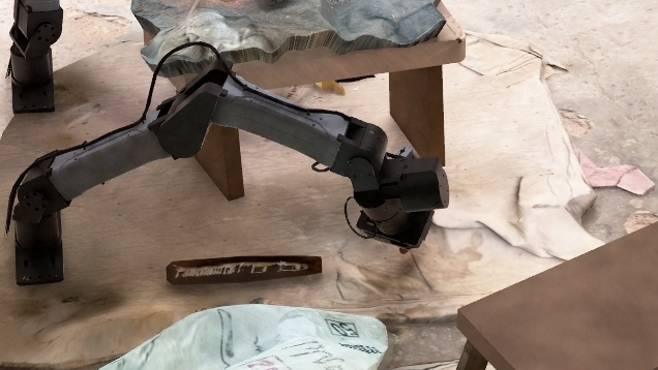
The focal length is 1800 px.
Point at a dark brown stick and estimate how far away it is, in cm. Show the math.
Pixel: (205, 276)
Edges: (166, 274), (321, 264)
Apparent span = √((321 - 166)² + (274 - 264)²) = 155 px
Actual span ≈ 22.7 cm
Depth = focal length · actual span / apparent span = 1800 · 22.7 / 155 = 263.6 cm
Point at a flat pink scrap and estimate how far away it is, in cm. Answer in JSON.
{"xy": [612, 176], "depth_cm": 289.9}
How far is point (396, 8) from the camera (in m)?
2.77
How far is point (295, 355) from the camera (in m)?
2.32
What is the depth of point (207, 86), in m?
2.45
